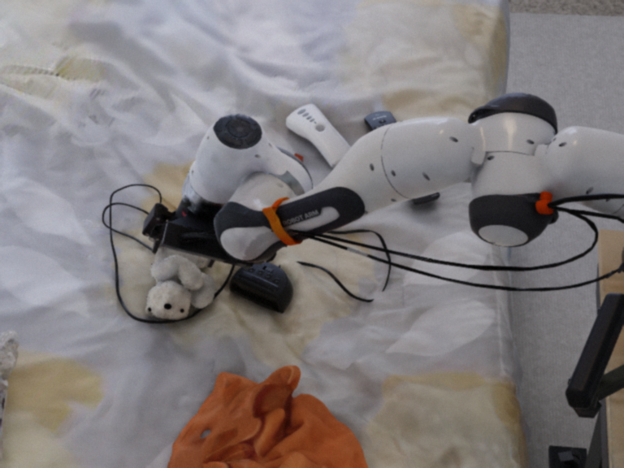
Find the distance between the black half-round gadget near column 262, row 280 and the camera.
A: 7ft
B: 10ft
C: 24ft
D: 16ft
B
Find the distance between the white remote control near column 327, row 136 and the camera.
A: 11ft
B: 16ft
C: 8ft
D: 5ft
A
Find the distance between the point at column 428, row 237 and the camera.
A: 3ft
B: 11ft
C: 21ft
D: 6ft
B
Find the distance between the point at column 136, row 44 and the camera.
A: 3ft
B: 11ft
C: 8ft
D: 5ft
B
